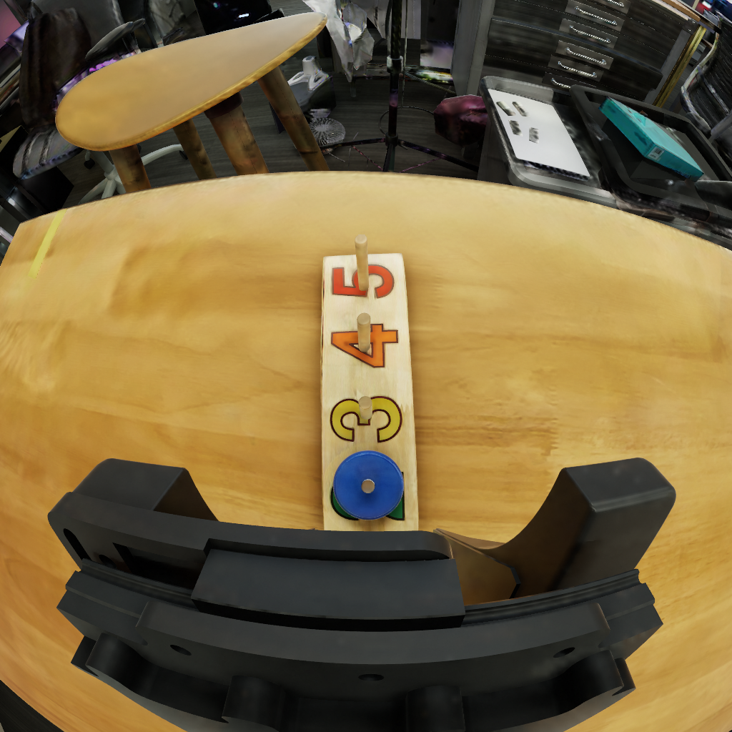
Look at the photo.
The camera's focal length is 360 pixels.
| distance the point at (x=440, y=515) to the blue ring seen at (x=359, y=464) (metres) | 0.06 |
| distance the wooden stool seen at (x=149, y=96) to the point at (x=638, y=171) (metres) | 0.94 |
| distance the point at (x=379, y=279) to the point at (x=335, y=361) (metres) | 0.06 |
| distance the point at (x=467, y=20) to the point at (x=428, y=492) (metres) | 1.44 |
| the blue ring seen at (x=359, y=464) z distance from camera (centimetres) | 19 |
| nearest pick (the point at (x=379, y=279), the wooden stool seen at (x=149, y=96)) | point at (x=379, y=279) |
